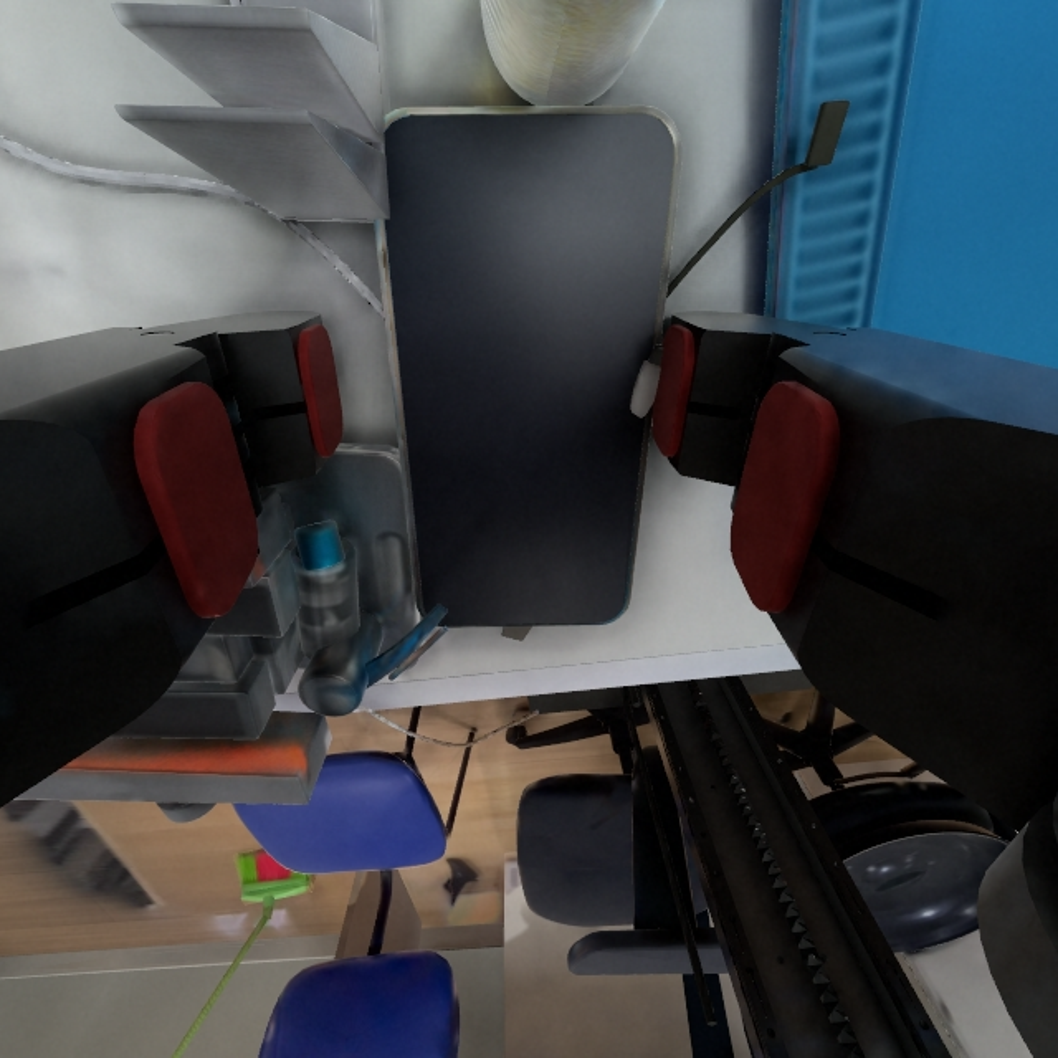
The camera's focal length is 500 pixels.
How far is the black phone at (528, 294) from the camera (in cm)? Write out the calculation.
True size ≈ 16.3 cm
Edge pixels: (528, 105), (528, 626)
Size in pixels = 626 − 105 = 521 px
Depth = focal length × true size / size in pixels = 500 × 16.3 / 521 = 15.6 cm
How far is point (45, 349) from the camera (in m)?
0.083
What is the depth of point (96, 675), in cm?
6.1
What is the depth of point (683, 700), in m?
0.754
